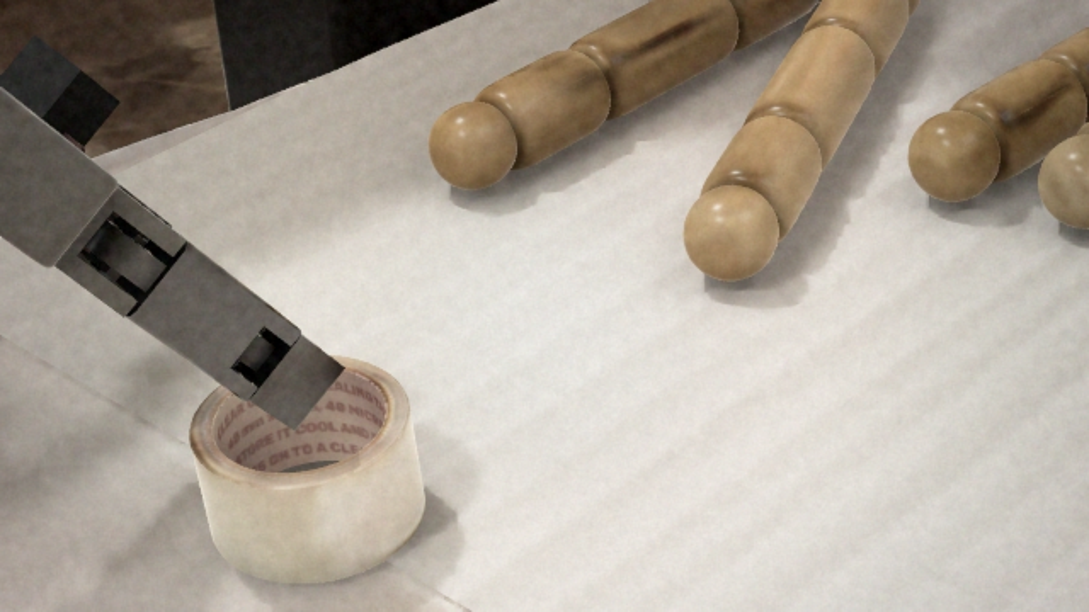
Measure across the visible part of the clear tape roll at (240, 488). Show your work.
Actual size ≈ 8.9 cm
Opposite edges: (202, 498), (416, 448)
Size in pixels = √((416 − 202)² + (498 − 448)²) = 220 px
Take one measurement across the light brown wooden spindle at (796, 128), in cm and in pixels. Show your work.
Actual size ≈ 4.7 cm
Opposite edges: (754, 104), (835, 150)
Size in pixels = √((835 − 754)² + (150 − 104)²) = 93 px
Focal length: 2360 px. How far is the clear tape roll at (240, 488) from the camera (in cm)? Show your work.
Distance = focal length × actual size ÷ size in pixels = 2360 × 8.9 ÷ 220 = 95.5 cm
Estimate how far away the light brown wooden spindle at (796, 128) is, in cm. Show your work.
Distance = focal length × actual size ÷ size in pixels = 2360 × 4.7 ÷ 93 = 119.3 cm
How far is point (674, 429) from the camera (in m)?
1.02
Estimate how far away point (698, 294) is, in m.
1.12
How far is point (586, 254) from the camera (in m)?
1.16
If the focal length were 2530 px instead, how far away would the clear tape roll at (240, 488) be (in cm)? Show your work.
Distance = focal length × actual size ÷ size in pixels = 2530 × 8.9 ÷ 220 = 102.3 cm
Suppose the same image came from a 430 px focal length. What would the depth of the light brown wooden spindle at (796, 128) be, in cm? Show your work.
Distance = focal length × actual size ÷ size in pixels = 430 × 4.7 ÷ 93 = 21.7 cm
